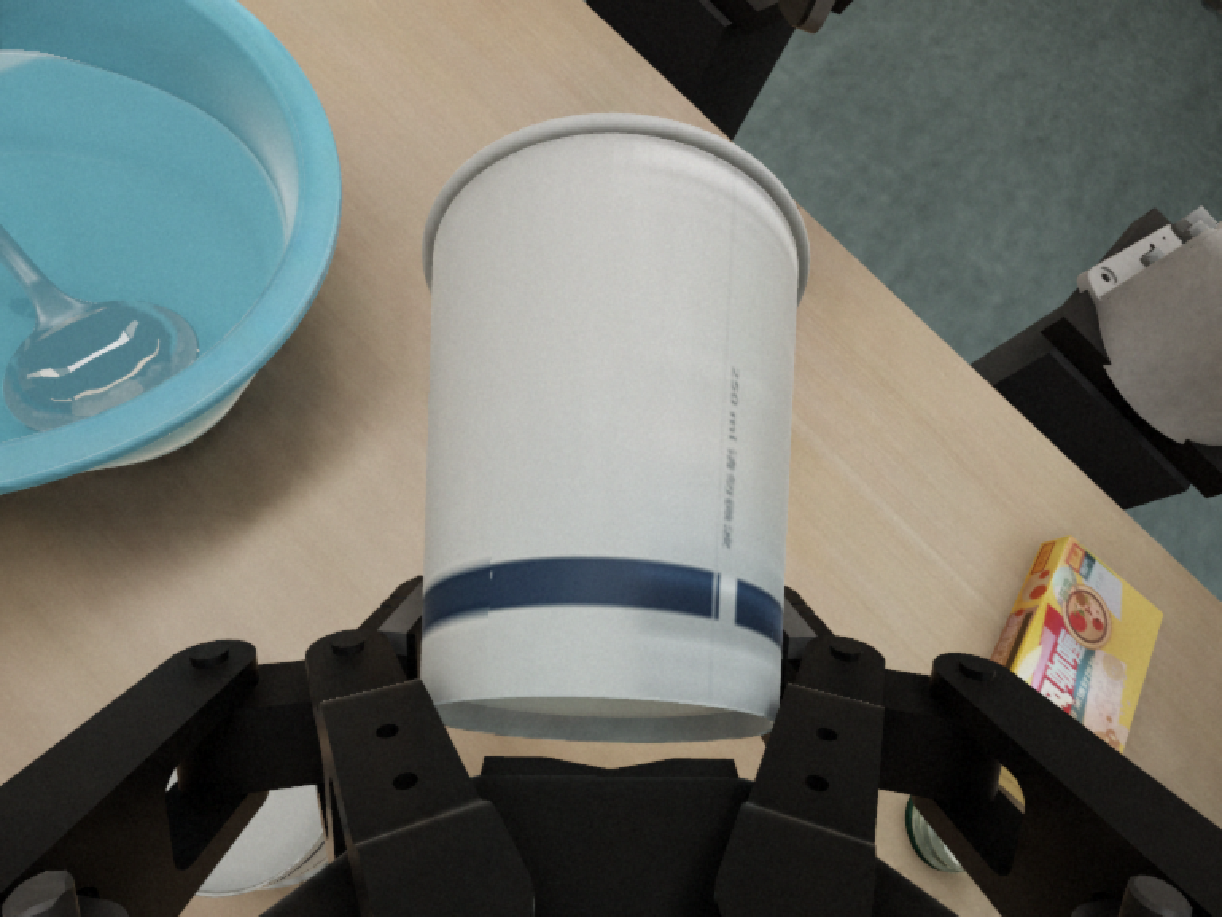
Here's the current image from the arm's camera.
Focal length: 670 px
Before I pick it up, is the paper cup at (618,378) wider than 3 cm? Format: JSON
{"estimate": true}
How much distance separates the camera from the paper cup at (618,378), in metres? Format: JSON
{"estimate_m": 0.094}
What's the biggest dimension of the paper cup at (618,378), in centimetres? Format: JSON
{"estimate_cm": 11.1}
